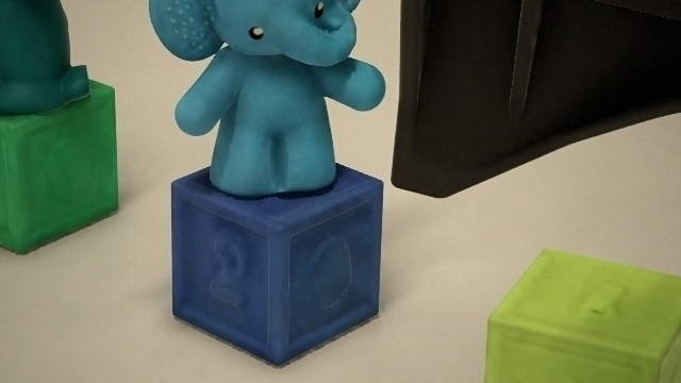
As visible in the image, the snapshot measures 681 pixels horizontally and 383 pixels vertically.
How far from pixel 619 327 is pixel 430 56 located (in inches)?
8.33

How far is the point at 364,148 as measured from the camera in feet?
2.70

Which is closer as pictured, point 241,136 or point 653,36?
point 653,36

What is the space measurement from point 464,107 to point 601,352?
0.19 m

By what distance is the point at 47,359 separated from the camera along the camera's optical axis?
652mm

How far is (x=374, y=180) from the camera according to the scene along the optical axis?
662mm

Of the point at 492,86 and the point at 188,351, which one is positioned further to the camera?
the point at 188,351

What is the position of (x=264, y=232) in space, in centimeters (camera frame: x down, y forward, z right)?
(1.4, 63.2, -2.5)

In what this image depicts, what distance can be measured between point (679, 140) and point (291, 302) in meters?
0.26

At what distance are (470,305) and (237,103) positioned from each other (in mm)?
121

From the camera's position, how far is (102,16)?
969 millimetres

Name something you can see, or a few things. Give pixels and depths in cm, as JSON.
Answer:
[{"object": "blue block", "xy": [278, 244], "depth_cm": 62.9}, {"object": "light blue toy", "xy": [302, 54], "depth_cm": 62.8}]

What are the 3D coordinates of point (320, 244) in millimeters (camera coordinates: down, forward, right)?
(18, 648, -7)

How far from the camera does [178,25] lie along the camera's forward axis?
631mm

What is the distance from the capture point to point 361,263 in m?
0.67

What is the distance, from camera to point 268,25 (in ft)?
2.04

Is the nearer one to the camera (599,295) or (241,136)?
(599,295)

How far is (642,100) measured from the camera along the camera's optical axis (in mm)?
367
